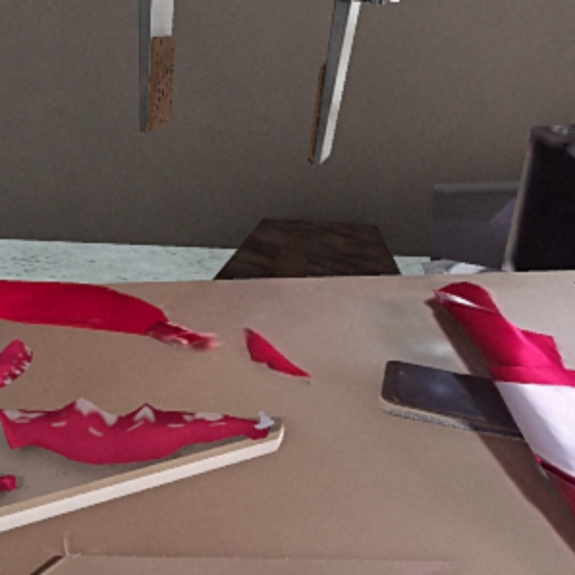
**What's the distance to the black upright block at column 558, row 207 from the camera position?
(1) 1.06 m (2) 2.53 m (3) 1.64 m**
3

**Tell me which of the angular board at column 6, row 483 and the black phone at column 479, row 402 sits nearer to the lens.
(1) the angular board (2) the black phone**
1

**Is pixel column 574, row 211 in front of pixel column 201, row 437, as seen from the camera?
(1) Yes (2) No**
2

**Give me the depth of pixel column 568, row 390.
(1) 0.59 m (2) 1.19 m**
1

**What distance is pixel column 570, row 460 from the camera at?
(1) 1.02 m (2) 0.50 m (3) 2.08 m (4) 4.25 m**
2

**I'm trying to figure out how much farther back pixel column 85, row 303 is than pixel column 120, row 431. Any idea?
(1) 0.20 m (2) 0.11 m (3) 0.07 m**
1

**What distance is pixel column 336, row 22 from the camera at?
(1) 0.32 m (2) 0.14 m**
1

